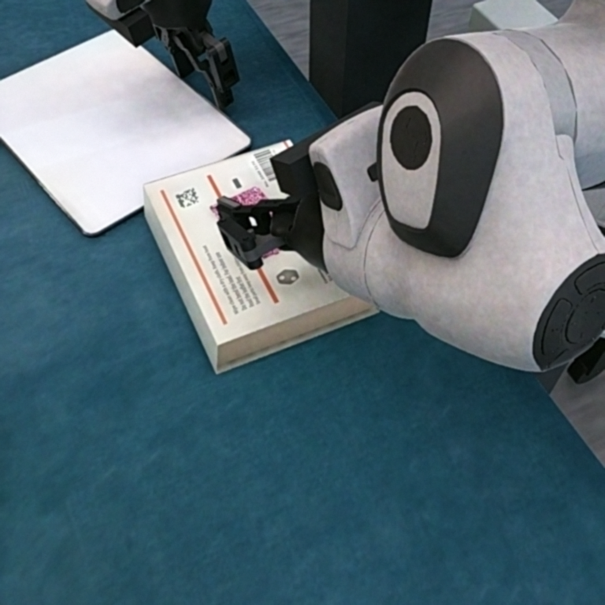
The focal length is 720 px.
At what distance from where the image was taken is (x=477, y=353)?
1.309ft

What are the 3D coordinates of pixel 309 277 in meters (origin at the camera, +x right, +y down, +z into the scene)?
(0.007, -0.023, 0.655)

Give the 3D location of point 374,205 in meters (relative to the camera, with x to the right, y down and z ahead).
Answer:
(0.045, -0.061, 0.449)

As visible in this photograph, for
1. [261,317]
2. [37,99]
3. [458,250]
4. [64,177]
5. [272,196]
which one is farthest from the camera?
[37,99]

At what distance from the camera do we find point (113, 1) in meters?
0.672

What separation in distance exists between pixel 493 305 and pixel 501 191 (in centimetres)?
5.8

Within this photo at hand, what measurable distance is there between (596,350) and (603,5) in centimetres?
105.7

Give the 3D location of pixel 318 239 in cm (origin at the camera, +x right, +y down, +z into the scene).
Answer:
(1.1, -4.3, 49.7)

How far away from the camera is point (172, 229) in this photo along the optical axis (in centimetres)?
68.8

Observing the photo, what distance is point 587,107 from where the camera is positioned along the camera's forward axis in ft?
1.201

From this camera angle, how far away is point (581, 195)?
0.361 m

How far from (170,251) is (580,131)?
41.7 cm

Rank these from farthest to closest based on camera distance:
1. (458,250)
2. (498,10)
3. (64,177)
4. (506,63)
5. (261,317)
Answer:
(498,10) > (64,177) > (261,317) > (458,250) > (506,63)

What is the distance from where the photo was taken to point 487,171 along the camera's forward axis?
350 millimetres

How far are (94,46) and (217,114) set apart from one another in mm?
208

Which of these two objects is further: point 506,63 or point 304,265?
point 304,265

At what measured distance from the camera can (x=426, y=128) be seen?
358 millimetres

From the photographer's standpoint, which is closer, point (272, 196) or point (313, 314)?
point (313, 314)

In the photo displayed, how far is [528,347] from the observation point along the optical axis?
36.2 cm

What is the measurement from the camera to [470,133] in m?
0.344

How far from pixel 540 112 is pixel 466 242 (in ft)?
0.235

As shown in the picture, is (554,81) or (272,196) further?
(272,196)

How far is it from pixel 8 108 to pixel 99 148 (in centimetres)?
13.6
